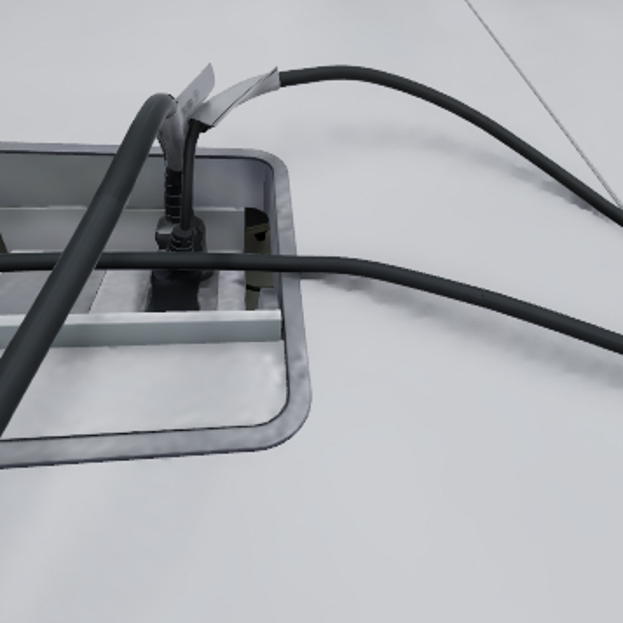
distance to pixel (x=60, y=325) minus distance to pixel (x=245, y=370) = -81 millimetres
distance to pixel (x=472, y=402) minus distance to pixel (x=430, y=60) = -167 millimetres
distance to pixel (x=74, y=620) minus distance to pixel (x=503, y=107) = -181 millimetres
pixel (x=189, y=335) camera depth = 198 millimetres
